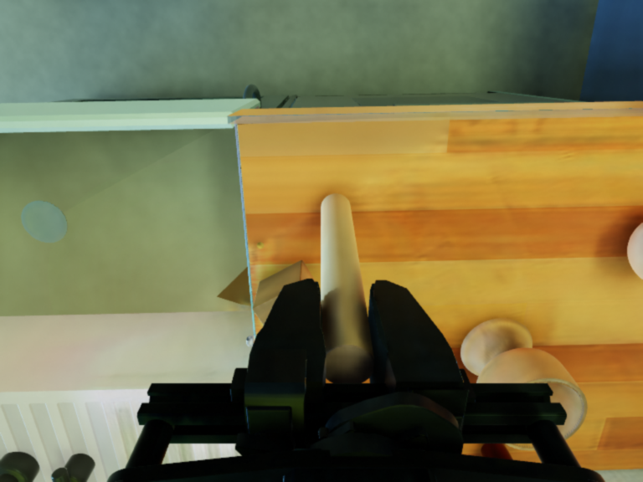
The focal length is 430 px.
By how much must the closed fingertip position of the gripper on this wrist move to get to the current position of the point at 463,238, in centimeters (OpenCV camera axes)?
(7.2, -2.5, 9.3)

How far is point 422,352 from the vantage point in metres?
0.104

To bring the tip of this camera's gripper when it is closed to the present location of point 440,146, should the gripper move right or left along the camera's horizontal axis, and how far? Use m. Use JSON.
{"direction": "right", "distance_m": 0.054}

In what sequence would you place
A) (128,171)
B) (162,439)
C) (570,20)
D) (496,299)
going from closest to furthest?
(162,439)
(496,299)
(128,171)
(570,20)

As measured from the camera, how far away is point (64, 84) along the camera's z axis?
2.313ft

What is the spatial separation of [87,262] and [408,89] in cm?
57.2

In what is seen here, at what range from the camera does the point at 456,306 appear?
25.3 centimetres

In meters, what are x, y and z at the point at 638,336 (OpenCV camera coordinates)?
(0.196, 0.059, 0.263)

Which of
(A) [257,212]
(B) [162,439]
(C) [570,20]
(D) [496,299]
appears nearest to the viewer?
(B) [162,439]

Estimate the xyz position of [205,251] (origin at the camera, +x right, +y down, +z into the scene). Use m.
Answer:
(-0.092, 0.008, 0.337)

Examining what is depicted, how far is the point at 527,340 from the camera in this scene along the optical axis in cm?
25.5

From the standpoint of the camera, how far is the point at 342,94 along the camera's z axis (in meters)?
0.718

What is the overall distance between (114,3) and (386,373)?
0.766m

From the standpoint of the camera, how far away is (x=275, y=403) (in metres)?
0.093

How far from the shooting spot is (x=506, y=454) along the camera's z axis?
28.1 centimetres

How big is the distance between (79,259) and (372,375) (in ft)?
0.986

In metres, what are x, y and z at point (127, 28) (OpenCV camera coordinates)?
(-0.308, -0.337, 0.676)

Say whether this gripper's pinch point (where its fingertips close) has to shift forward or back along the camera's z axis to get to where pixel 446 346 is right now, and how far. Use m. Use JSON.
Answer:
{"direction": "back", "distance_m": 0.038}

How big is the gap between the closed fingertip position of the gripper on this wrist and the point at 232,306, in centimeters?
23.0

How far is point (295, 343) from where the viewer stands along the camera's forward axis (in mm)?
109

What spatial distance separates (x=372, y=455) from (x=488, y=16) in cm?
76.1

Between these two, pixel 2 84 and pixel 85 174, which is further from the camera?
pixel 2 84

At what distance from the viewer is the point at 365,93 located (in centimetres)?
71.8

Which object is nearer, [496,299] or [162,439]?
[162,439]

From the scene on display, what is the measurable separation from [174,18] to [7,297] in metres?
0.512

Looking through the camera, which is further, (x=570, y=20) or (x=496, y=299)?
(x=570, y=20)

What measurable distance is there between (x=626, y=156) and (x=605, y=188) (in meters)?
0.019
